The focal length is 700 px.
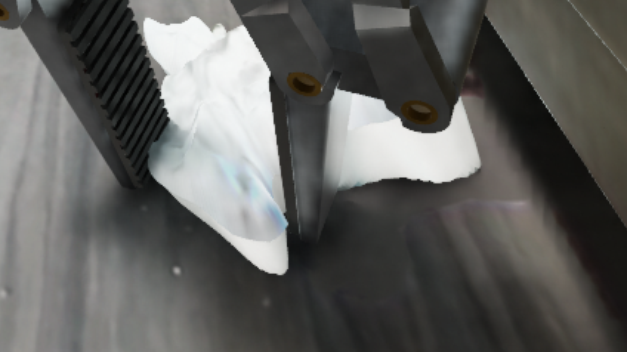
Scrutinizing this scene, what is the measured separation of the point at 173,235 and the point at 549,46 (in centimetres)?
10.1

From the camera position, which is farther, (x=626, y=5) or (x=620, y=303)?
(x=620, y=303)

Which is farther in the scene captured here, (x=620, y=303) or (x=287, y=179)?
(x=620, y=303)

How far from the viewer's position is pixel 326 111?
0.421 feet

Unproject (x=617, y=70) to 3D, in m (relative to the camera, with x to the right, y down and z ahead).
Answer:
(0.055, -0.019, 0.130)

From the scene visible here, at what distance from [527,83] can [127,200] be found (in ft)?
0.461

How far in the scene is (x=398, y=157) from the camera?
0.200 meters

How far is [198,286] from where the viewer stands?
0.170 metres

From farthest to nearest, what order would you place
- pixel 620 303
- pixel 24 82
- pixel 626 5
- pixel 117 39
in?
pixel 24 82, pixel 620 303, pixel 117 39, pixel 626 5

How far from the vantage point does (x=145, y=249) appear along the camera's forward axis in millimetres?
177

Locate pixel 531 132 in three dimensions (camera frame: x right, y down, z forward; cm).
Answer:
(6.9, -1.4, 22.4)

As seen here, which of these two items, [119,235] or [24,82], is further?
[24,82]

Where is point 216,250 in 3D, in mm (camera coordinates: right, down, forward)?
(-25, 19, 179)

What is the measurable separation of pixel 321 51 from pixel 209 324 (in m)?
0.080

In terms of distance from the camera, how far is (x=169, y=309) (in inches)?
6.48

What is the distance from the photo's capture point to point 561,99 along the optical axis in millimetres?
149

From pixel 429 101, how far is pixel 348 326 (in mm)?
75

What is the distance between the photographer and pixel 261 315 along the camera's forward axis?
16.6 cm

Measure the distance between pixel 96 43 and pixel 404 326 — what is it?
0.095 m

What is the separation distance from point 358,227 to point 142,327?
0.063m

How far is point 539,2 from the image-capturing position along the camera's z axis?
155 millimetres

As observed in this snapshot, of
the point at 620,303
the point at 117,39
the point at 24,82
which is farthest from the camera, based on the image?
the point at 24,82

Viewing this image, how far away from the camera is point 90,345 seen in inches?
6.14
